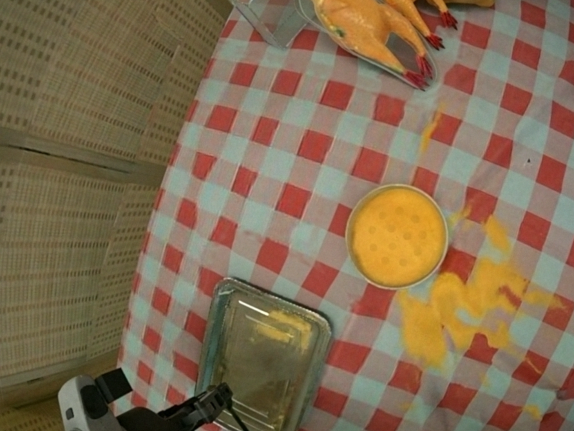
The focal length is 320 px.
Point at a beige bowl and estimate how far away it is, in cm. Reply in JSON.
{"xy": [367, 198], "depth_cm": 36.6}
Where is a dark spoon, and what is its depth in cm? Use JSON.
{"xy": [230, 400], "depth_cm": 37.9}
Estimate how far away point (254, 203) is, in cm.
46.4
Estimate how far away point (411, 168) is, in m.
0.40
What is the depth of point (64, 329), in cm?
64.1
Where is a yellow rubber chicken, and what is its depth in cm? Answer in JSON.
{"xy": [366, 30], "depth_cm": 33.8}
